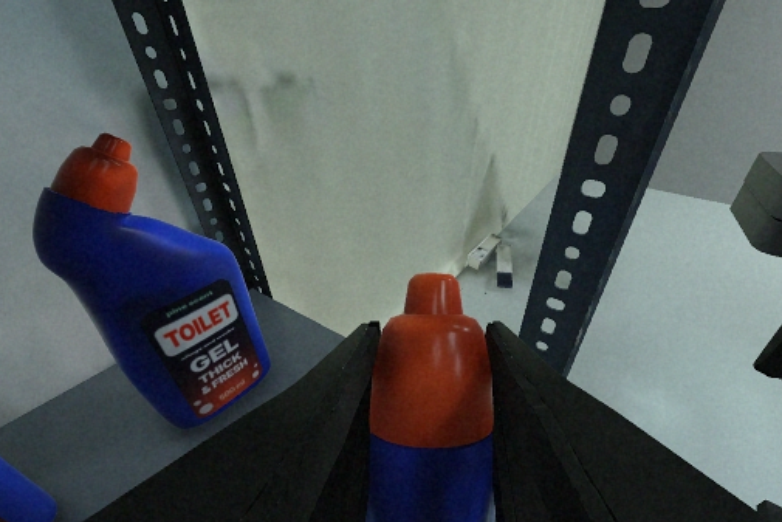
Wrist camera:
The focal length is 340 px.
How far do the fingertips need to slide left or right to match up with the blue bottle @ [163, 285]? Answer in centimetres. Format: JSON Use signs: + is right.
=> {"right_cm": -17.3}
In this picture, how far from the camera is the blue bottle @ [163, 285]? Answer in centimetres. Format: JSON
=> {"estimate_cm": 21.4}
